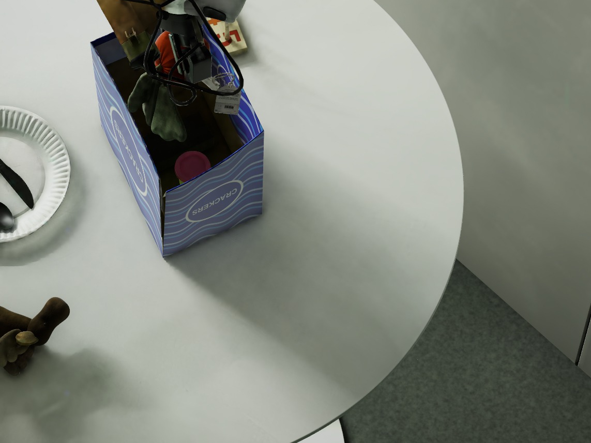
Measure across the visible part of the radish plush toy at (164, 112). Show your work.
Actual span ~ 9.2 cm
Endpoints: (135, 86), (186, 132)
Apparent span = sqrt((186 - 135)**2 + (132 - 86)**2) = 69 px
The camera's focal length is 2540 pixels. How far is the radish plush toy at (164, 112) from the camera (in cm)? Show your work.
Depth = focal length * actual span / apparent span = 2540 * 9.2 / 69 = 338.7 cm
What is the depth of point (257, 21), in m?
3.820
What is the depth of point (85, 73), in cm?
377.1
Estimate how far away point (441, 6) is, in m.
4.206
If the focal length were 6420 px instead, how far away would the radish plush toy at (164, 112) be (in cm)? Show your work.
Depth = focal length * actual span / apparent span = 6420 * 9.2 / 69 = 856.0 cm
